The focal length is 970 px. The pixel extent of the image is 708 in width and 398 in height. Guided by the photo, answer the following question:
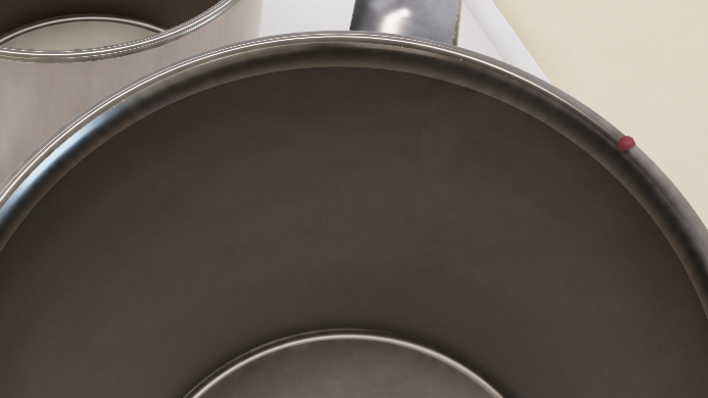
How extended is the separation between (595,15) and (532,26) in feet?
0.070

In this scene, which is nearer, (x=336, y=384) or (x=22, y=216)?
(x=22, y=216)

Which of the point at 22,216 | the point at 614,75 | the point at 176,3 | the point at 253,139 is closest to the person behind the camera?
the point at 22,216

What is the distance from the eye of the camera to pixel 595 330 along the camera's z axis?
130 millimetres

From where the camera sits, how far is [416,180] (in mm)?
136

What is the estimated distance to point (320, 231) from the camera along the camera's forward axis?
0.149 metres

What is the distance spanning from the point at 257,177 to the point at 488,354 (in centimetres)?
5.7

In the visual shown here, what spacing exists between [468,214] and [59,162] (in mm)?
57

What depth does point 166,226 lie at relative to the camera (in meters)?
0.132

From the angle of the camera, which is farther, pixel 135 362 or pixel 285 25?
pixel 285 25

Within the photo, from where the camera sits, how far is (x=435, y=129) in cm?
12.5

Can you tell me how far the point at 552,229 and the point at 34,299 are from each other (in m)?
0.065

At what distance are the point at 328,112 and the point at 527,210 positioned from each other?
0.096 ft

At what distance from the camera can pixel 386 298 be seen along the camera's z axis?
16.7 cm

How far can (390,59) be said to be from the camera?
0.382ft

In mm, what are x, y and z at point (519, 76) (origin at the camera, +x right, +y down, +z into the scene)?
(19, -14, 112)

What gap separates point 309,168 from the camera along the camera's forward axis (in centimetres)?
13.5

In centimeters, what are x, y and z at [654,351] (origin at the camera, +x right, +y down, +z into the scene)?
(3.6, 1.8, 11.5)

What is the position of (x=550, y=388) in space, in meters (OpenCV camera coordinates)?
(0.031, 0.030, 0.154)

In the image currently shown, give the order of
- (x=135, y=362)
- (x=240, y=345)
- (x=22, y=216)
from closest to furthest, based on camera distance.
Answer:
(x=22, y=216)
(x=135, y=362)
(x=240, y=345)

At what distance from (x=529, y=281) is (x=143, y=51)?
76 millimetres

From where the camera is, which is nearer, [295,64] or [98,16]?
[295,64]

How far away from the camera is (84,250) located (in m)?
0.121
